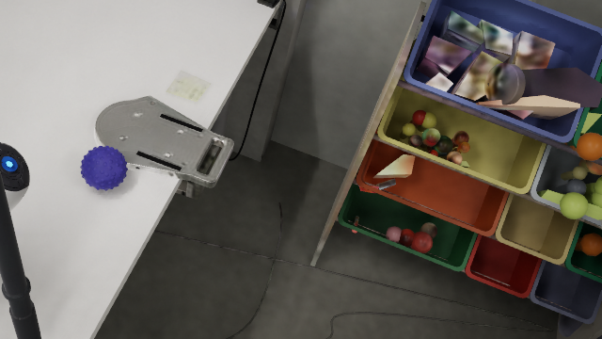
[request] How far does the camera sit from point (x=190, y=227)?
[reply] 215 cm
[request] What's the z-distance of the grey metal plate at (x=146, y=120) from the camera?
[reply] 140 cm
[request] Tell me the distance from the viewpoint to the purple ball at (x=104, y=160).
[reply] 125 cm
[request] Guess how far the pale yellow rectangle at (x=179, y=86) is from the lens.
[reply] 150 cm
